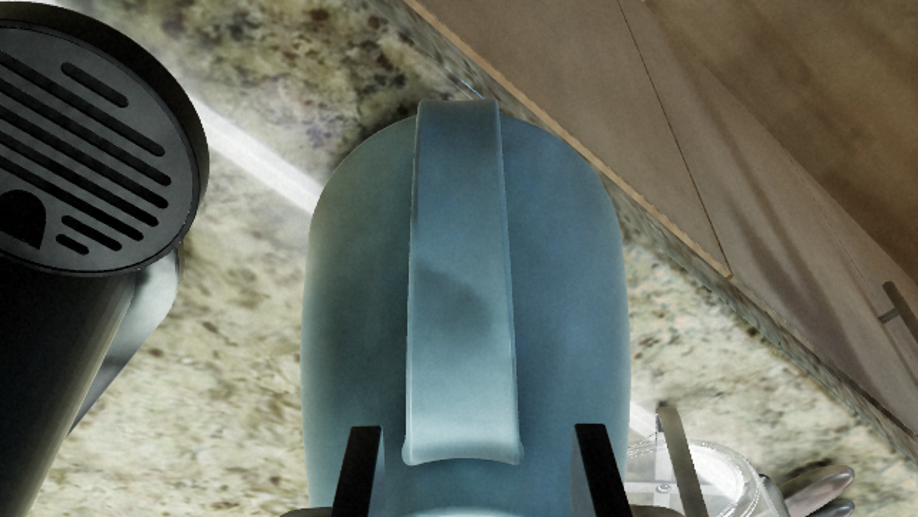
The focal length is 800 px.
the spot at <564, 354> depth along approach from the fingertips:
0.06 m
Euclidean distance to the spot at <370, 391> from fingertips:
0.05 m
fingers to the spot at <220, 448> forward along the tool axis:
0.22 m
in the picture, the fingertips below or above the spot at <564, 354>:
below
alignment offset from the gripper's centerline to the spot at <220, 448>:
0.14 m to the left, 0.15 m down
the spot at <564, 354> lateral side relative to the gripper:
right
